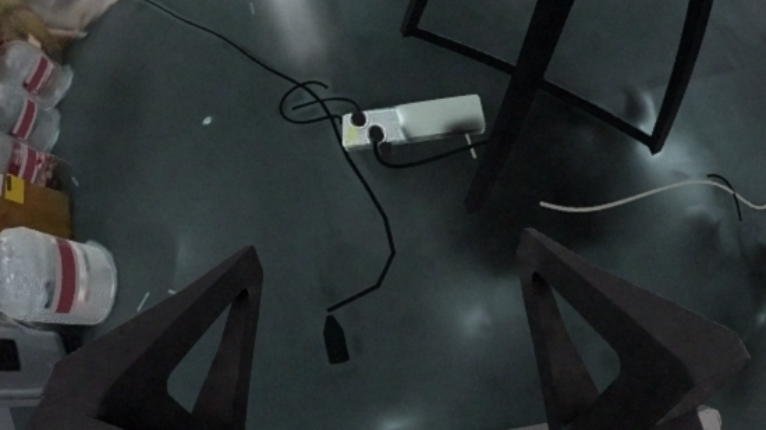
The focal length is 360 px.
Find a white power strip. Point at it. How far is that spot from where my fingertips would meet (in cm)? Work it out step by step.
Where the fingertips would meet: pixel (387, 253), depth ≈ 11.5 cm
White power strip: pixel (396, 117), depth ≈ 83.7 cm
Forward = object depth - fingertip depth = 83.7 - 11.5 = 72.2 cm
Right of the fingertips ≈ 0.1 cm
Down from the fingertips ≈ -21.0 cm
Straight-line distance = sqrt(forward^2 + right^2 + down^2) = sqrt(72.2^2 + 0.1^2 + (-21.0)^2) = 75.2 cm
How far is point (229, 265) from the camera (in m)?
0.093
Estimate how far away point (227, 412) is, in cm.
8.2
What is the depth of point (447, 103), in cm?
83.4
